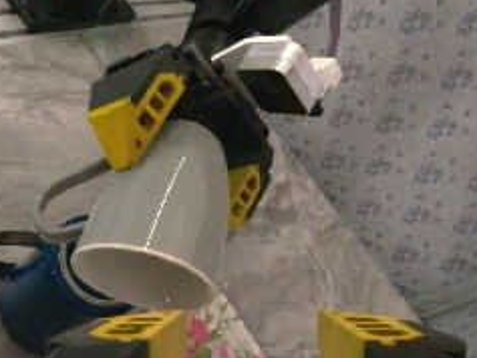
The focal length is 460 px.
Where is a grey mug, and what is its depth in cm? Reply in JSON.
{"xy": [162, 202], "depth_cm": 24.0}
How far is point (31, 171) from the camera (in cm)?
43.8
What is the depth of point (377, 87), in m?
0.798
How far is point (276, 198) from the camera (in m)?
0.723
